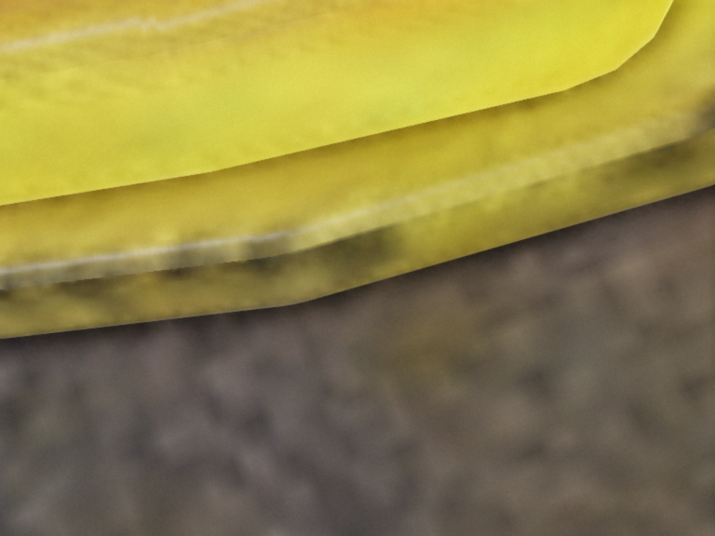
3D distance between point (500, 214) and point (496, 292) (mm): 18
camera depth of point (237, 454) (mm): 474
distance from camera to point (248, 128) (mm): 465
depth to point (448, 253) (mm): 481
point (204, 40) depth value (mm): 443
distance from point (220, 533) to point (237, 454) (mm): 18
